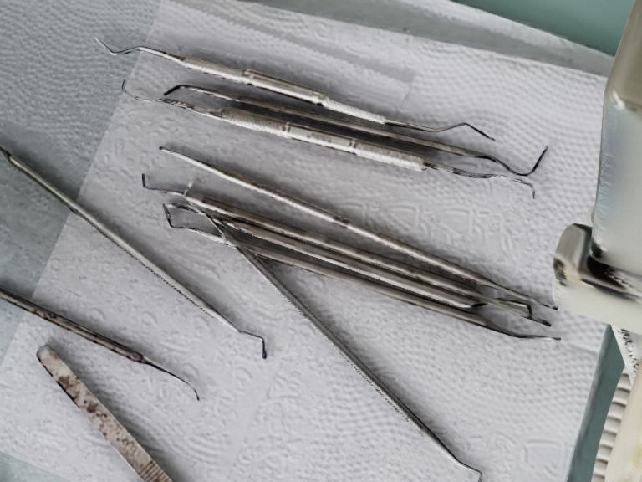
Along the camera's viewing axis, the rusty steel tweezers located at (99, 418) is 61.0 cm out.
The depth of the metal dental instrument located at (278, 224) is 62.6 cm.
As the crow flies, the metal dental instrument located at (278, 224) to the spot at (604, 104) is 28.8 cm.
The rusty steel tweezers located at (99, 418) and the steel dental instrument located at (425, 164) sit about 16.1 cm from each other.
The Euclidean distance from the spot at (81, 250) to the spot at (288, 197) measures 8.7 cm.
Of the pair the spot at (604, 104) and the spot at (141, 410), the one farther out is the spot at (141, 410).
